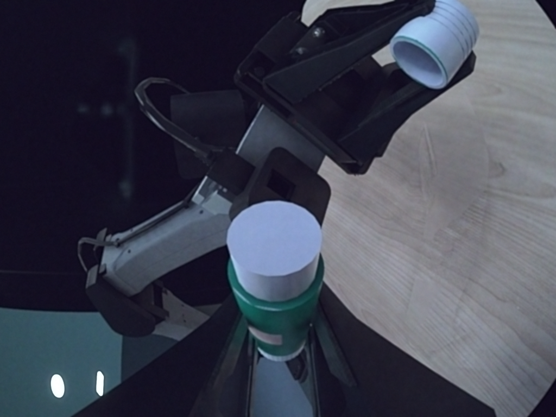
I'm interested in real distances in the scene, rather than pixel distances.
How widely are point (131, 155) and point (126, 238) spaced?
1212mm

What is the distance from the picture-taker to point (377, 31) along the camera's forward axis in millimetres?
71

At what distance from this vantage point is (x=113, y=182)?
4.080 feet

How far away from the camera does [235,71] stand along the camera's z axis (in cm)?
118.5

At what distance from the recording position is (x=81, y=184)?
1166mm

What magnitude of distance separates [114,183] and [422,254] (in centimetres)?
149.6

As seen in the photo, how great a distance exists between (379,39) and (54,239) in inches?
73.10

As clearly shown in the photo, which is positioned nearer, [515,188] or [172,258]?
[515,188]

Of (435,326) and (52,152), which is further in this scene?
(52,152)

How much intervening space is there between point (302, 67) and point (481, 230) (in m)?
0.190

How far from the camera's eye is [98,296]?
0.219 metres

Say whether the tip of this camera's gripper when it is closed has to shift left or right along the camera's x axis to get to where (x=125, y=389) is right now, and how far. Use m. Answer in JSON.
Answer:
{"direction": "left", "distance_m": 0.029}

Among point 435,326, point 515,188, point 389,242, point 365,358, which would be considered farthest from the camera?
point 389,242

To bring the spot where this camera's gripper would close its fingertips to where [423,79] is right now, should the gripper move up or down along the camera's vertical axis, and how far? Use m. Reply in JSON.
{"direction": "up", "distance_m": 0.082}

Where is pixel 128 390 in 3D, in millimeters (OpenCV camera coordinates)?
(-27, 33, 33)

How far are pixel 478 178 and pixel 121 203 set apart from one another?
5.116 ft

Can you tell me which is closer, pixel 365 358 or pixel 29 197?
pixel 365 358

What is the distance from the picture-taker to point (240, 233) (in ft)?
0.175

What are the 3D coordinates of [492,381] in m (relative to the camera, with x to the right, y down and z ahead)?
(0.190, 0.153, 0.131)

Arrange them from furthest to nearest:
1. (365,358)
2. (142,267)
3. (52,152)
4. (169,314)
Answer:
1. (52,152)
2. (169,314)
3. (142,267)
4. (365,358)

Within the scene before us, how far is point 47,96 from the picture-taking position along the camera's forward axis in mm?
885

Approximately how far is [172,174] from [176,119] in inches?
50.58

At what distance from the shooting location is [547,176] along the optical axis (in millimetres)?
109

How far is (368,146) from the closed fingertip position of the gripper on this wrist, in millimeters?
83

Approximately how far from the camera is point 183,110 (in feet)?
0.581

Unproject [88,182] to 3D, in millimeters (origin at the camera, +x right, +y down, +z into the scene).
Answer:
(-1072, -149, 1171)

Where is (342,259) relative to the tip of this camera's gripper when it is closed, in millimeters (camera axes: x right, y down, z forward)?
(91, 39, 254)
